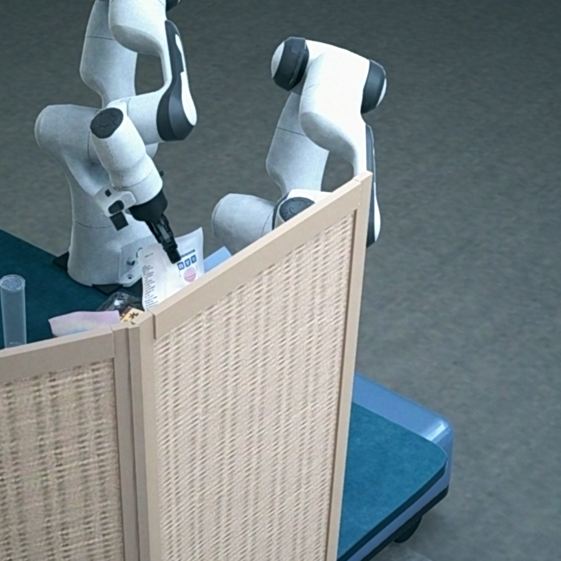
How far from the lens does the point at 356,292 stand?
361.4 centimetres

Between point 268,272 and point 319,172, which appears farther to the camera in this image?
point 319,172

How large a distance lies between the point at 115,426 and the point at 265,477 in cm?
44.1

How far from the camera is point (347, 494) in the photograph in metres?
4.35

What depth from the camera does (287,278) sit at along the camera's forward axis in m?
3.44

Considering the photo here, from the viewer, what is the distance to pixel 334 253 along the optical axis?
11.548ft

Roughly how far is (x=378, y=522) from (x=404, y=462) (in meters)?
0.18

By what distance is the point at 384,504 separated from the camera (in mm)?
4330

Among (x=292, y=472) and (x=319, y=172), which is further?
(x=319, y=172)

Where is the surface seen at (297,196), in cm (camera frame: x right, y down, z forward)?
(2.9, -14.8, 403.4)

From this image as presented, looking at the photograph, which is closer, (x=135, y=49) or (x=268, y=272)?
(x=268, y=272)

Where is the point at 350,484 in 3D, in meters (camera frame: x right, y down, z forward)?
(0.133, 0.386, 4.375)

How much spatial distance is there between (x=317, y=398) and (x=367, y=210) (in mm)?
333

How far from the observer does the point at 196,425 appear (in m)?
3.42

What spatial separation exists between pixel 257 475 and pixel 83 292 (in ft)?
4.31

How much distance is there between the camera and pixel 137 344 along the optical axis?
3.19m

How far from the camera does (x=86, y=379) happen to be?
3208 millimetres
